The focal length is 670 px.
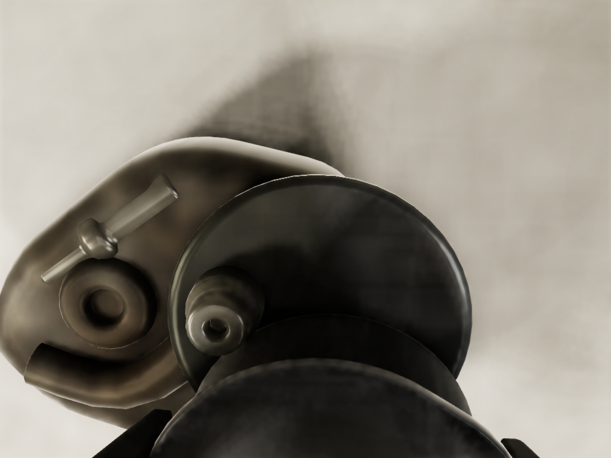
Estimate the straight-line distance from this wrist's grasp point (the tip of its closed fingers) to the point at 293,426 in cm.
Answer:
2.7

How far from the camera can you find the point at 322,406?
0.277ft

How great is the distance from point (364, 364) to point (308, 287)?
0.019 meters

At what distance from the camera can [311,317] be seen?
0.327 feet

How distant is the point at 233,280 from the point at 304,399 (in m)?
0.021

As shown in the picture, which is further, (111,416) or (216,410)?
(111,416)

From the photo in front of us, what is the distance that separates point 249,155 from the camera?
0.108m

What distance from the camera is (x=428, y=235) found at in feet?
0.317

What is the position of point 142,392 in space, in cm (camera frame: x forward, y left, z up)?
(11.0, 2.7, -2.7)

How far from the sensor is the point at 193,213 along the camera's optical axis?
0.348ft

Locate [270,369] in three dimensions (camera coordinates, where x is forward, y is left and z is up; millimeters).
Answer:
(83, 4, -18)

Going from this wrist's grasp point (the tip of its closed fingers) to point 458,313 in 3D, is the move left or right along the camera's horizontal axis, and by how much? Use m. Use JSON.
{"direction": "right", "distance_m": 0.019}

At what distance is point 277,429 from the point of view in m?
0.086

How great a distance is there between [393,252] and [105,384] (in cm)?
5.3

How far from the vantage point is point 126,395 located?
0.111m

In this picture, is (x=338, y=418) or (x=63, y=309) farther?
(x=63, y=309)

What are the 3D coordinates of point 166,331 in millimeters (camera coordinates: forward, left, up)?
(113, 24, -17)

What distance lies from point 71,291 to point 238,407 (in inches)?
1.57

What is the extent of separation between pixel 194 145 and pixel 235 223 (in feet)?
0.060

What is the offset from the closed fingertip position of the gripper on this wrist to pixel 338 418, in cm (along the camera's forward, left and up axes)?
(-2.4, 0.0, 1.3)

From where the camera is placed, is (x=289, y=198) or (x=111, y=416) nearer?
(x=289, y=198)

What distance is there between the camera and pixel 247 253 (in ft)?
0.325

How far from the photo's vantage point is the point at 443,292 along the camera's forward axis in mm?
99
